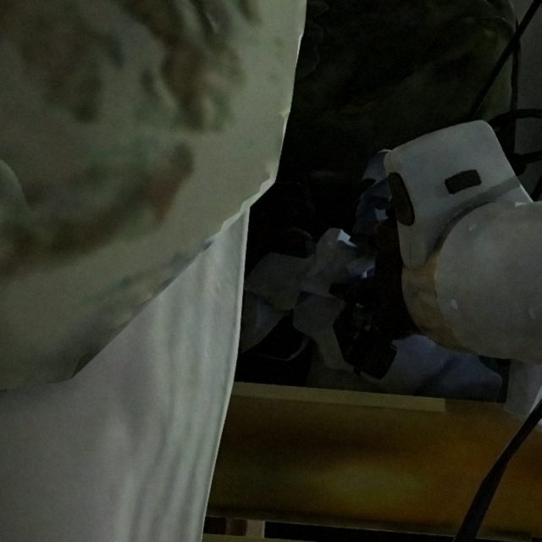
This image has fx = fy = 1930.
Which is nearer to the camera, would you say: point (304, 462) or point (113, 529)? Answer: point (113, 529)
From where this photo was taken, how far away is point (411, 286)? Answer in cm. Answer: approx. 109.0 cm
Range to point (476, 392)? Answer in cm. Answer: approx. 128.7 cm
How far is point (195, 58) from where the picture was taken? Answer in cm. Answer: approx. 75.7 cm
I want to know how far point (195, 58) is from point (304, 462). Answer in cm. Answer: approx. 59.3 cm
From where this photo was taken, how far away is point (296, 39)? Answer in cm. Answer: approx. 79.0 cm
